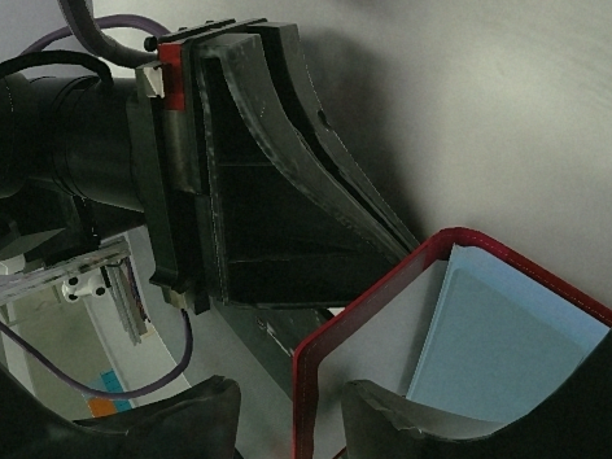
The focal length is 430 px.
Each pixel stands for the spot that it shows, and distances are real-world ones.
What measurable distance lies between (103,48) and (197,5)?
16.3 cm

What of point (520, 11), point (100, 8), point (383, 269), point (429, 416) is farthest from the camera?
point (100, 8)

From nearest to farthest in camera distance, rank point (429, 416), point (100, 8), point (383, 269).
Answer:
point (429, 416) < point (383, 269) < point (100, 8)

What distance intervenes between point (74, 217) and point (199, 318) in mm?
207

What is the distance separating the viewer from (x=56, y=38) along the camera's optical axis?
18.7 centimetres

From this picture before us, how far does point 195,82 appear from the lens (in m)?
0.117

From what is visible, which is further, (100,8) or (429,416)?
(100,8)

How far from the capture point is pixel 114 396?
348mm

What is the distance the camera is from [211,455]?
0.291ft

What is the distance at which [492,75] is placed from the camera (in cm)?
11.7

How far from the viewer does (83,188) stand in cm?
16.3

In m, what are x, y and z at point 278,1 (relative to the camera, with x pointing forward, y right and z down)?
(0.183, -0.013, -0.107)

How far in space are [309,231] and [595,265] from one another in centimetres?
10.0

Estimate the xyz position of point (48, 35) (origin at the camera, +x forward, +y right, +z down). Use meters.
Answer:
(0.186, -0.138, -0.103)

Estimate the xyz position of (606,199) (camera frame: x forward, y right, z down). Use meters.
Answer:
(0.101, 0.084, -0.007)

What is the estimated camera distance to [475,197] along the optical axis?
139 millimetres

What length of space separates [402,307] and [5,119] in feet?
0.512

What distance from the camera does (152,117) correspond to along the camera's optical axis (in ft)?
0.393

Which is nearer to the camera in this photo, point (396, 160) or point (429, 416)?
point (429, 416)

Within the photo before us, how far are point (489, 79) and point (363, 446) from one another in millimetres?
110

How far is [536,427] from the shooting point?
35 millimetres

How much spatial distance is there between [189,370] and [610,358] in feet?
2.449

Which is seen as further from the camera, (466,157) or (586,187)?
(466,157)
